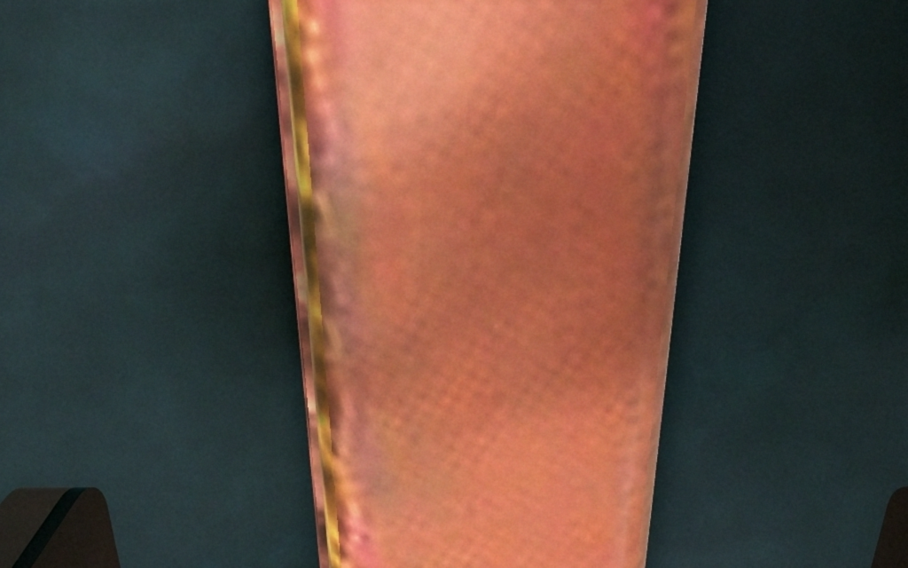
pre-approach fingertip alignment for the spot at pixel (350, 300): 1.6 cm to the left / 2.0 cm up
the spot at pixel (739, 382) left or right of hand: right
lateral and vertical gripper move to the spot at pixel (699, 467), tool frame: 3.5 cm to the right / 2.1 cm down
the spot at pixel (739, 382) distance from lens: 12.5 cm
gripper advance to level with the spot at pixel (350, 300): 1.6 cm
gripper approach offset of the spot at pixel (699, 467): 4.1 cm
